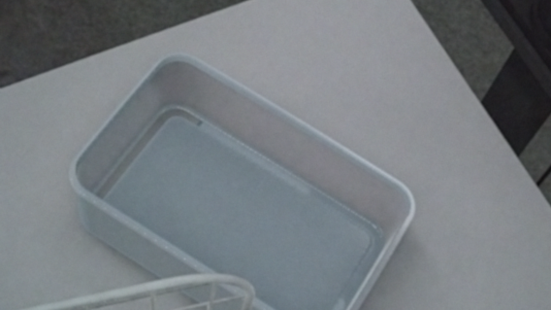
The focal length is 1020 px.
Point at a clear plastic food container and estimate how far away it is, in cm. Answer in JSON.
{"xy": [302, 196], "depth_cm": 69.4}
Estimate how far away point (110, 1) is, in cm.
150.0
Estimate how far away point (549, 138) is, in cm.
153.4
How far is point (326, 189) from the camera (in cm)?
69.6
